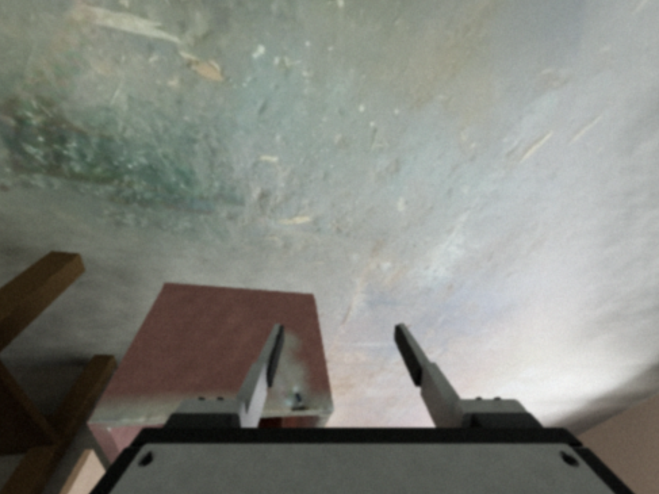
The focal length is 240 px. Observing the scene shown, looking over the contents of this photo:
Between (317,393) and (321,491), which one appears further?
(317,393)

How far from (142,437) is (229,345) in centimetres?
37.3

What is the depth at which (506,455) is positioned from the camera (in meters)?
0.076

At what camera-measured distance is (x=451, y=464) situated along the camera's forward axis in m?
0.073

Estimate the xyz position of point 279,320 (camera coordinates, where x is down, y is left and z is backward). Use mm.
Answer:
(162, 106, -489)

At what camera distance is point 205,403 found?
3.76 inches

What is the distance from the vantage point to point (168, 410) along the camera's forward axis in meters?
0.316

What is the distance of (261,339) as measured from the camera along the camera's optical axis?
1.452 ft

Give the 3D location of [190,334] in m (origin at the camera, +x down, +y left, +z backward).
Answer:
(0.163, 0.247, -0.412)

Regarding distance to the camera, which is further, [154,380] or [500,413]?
[154,380]

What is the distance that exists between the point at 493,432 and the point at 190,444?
0.339 ft

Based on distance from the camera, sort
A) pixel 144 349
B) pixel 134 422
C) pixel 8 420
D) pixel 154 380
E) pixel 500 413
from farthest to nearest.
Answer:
pixel 8 420, pixel 144 349, pixel 154 380, pixel 134 422, pixel 500 413

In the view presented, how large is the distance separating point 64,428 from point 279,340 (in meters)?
1.170

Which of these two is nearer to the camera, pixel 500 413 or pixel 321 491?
pixel 321 491

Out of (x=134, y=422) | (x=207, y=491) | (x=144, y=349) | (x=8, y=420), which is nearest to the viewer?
(x=207, y=491)

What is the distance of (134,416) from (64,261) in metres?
0.659

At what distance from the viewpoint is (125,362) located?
35.0cm

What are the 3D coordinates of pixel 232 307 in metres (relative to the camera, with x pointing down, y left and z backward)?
(0.135, 0.202, -0.483)

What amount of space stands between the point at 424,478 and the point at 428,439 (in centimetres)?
1.3

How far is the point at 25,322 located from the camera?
564mm

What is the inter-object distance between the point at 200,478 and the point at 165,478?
10 mm

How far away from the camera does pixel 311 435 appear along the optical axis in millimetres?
81

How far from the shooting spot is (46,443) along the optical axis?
708mm
